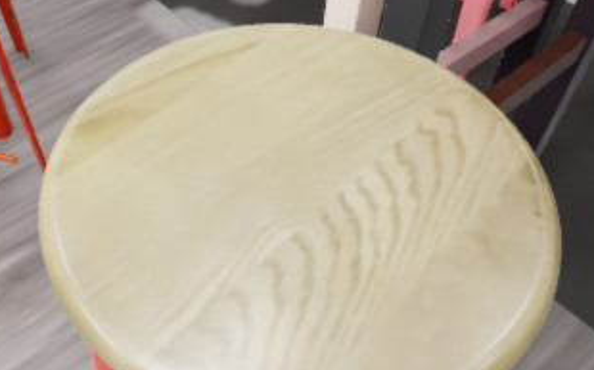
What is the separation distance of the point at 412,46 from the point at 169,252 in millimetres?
410

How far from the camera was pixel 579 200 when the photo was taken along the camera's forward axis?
1.361 m

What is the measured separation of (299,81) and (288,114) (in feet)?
0.120

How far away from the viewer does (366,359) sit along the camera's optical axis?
37.3 centimetres

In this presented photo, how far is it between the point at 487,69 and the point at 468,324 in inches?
50.36

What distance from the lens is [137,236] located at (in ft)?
1.338

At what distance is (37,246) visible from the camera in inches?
46.47

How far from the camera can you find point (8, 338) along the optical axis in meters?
1.063

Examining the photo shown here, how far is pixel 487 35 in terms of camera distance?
114.8 cm

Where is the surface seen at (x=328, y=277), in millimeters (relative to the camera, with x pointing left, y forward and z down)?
(-17, 404, 54)

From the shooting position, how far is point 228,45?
0.532m

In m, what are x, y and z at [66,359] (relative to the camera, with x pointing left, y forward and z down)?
(0.374, 1.052, 0.283)

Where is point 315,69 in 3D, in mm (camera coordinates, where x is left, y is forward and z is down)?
(-13, 520, -89)

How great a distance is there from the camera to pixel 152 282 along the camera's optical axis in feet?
1.275

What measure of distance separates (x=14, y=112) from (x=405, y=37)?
39.11 inches

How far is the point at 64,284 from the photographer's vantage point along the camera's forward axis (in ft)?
1.259
